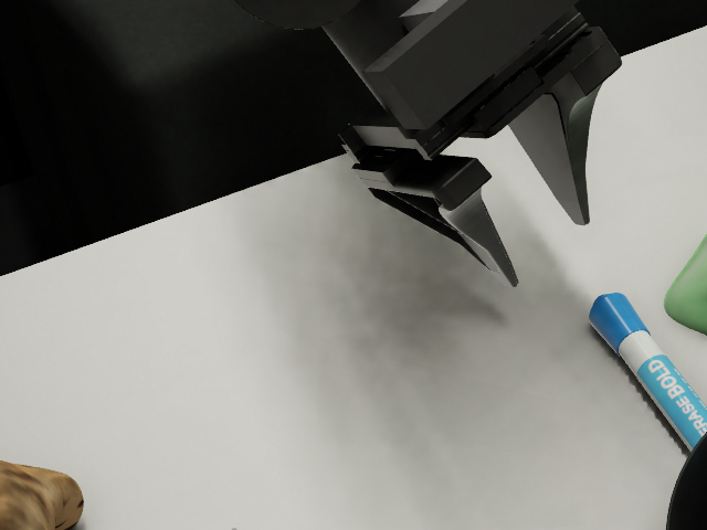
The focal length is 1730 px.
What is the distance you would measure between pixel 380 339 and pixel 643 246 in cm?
13.1

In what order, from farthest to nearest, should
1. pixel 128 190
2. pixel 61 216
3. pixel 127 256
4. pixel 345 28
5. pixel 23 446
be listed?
pixel 61 216
pixel 128 190
pixel 127 256
pixel 23 446
pixel 345 28

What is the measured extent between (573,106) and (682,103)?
0.212m

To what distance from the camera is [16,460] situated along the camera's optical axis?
29.94 inches

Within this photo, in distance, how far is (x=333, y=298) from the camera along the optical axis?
803 mm

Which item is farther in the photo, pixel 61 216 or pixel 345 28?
pixel 61 216

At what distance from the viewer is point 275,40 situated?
87.1cm

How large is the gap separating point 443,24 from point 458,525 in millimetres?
227

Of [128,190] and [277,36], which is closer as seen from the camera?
[277,36]

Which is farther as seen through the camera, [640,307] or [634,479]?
[640,307]

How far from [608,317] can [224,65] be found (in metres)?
0.243

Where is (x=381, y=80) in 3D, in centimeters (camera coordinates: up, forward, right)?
(6.3, 58.5, 1.0)

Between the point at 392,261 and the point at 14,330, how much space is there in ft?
0.593

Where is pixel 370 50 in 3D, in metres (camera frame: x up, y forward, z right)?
(0.082, 0.658, 0.007)

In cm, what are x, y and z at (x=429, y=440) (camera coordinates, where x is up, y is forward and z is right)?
(-7.5, 74.0, 3.2)

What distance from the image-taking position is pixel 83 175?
3.381 ft

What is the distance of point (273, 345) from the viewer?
78.8 centimetres

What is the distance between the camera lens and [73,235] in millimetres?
1144

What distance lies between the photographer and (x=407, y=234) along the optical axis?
826mm

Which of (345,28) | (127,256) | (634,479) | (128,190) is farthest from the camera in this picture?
(128,190)

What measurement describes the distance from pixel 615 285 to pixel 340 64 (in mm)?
202

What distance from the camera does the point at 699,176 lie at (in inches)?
32.60

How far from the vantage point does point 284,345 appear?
0.787m
